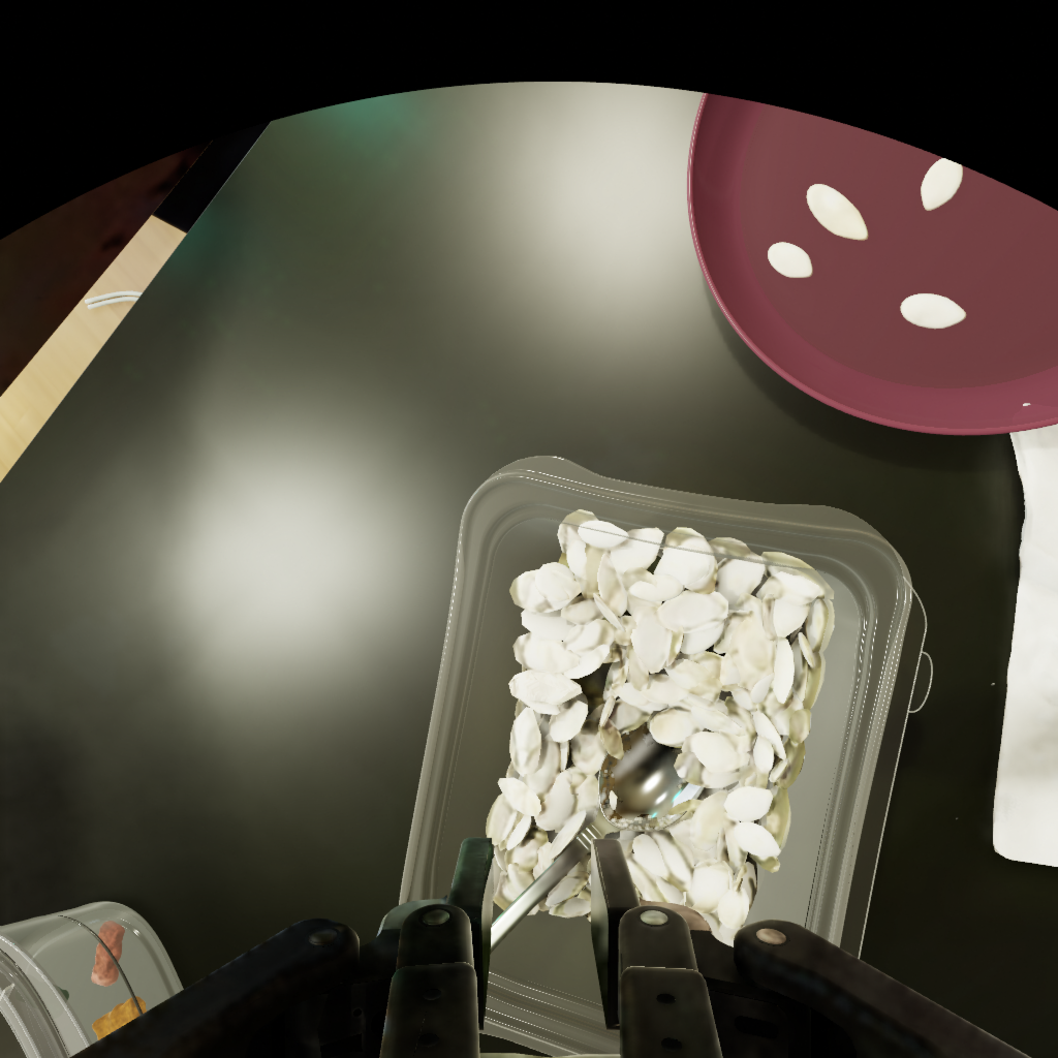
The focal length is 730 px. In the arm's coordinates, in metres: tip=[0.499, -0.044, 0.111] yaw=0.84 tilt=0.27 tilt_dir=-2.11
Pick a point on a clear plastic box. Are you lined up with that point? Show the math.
Clear plastic box: at (873, 720)
Where the gripper would land: (608, 748)
Error right in the image ≈ 0.082 m
Error up in the image ≈ 0.028 m
Image right, in the arm's axes = (cos(yaw), sin(yaw)) = (cos(0.84), sin(0.84)) = (0.667, 0.745)
Image up, in the arm's axes = (-sin(yaw), cos(yaw)) = (-0.745, 0.667)
Move = error right · image right + error up · image up = 0.082 · (0.667, 0.745) + 0.028 · (-0.745, 0.667) = (0.034, 0.080) m
Target = tip + move = (0.499, -0.044) + (0.034, 0.080) = (0.533, 0.036) m
Distance to move = √(0.034² + 0.080²) = 0.087 m
Lined up (within 0.02 m)? 0.087 ≥ 0.02, so no
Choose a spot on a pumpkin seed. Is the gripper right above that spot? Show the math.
Pumpkin seed: at (932, 185)
Where the gripper would land: (608, 748)
Error right in the image ≈ 0.109 m
Error up in the image ≈ 0.202 m
Image right, in the arm's axes = (cos(yaw), sin(yaw)) = (cos(0.84), sin(0.84)) = (0.667, 0.745)
Image up, in the arm's axes = (-sin(yaw), cos(yaw)) = (-0.745, 0.667)
Move = error right · image right + error up · image up = 0.109 · (0.667, 0.745) + 0.202 · (-0.745, 0.667) = (-0.078, 0.216) m
Target = tip + move = (0.499, -0.044) + (-0.078, 0.216) = (0.421, 0.172) m
Distance to move = √((-0.078)² + 0.216²) = 0.230 m
Lined up (within 0.02 m)? 0.230 ≥ 0.02, so no
